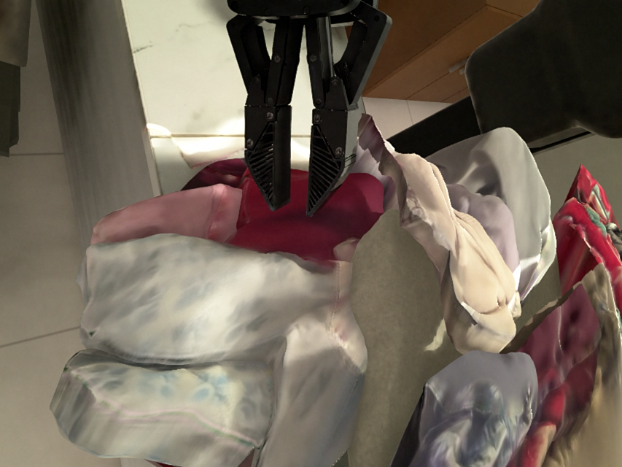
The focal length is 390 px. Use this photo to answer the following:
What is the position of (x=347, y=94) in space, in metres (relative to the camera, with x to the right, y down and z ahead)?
(0.022, -0.086, 0.243)

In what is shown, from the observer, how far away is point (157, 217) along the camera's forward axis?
319 mm

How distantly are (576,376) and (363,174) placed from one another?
197mm

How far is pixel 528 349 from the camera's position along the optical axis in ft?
0.824

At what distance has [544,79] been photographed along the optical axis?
0.565 metres

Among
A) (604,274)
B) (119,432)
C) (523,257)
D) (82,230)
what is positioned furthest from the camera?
(82,230)

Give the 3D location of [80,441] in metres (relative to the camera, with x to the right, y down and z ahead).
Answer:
(-0.133, 0.119, 0.216)

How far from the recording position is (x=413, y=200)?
23.3 centimetres

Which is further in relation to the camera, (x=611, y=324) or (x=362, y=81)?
(x=611, y=324)

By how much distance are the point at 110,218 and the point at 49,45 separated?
127.6cm

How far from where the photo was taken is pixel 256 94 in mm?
258

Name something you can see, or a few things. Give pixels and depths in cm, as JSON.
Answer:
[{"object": "grey garment", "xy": [480, 163], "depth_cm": 29.2}, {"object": "pale floral cloth", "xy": [162, 371], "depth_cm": 23.7}, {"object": "cream garment", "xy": [470, 300], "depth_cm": 23.3}]

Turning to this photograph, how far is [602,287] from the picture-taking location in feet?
1.024

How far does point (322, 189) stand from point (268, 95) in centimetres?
7.1

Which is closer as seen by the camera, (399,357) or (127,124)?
(399,357)

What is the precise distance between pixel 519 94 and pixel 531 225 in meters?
0.391

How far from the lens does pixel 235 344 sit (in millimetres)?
244

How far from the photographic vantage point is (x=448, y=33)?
1.796 m
